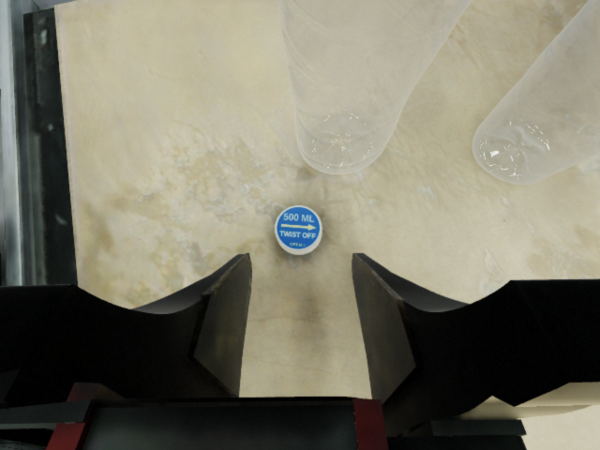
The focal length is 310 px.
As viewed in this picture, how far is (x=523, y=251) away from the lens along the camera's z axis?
196 mm

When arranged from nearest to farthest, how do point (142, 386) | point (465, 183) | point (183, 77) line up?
point (142, 386)
point (465, 183)
point (183, 77)

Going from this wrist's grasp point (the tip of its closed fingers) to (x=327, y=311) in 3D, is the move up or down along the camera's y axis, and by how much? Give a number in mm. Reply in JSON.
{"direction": "down", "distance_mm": 42}

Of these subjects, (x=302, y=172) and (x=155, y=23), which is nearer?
(x=302, y=172)

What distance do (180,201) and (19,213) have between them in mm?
112

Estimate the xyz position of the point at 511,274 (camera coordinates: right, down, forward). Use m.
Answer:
(0.133, 0.031, 0.193)

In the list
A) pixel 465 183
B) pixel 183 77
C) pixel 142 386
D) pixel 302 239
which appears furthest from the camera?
pixel 183 77

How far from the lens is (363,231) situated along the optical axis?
0.202 meters

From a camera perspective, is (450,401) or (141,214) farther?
(141,214)

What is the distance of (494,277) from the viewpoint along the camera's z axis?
0.634ft

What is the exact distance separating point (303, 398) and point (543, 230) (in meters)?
0.229

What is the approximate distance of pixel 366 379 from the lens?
0.604 ft

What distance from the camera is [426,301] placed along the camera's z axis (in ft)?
0.269

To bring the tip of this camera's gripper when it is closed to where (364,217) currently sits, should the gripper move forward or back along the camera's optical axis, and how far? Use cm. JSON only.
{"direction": "forward", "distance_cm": 5.3}

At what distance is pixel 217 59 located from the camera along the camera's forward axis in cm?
23.0

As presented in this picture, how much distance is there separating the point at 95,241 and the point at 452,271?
0.772 ft

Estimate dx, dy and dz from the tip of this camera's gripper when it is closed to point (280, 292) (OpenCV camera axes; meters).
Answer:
(-0.013, 0.031, 0.045)

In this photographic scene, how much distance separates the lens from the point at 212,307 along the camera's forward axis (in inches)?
3.70

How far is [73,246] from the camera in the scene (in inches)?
8.67

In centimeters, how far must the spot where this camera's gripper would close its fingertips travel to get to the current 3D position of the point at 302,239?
3.5

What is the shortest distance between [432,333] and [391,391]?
0.039m

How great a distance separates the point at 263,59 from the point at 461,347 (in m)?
0.234

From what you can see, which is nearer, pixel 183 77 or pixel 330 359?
pixel 330 359

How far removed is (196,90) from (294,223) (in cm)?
12.8

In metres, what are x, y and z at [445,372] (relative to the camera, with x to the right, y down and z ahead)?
(0.029, 0.030, 0.062)

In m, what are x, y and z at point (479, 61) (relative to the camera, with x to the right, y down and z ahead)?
(0.131, -0.119, 0.224)

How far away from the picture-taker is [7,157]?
219 millimetres
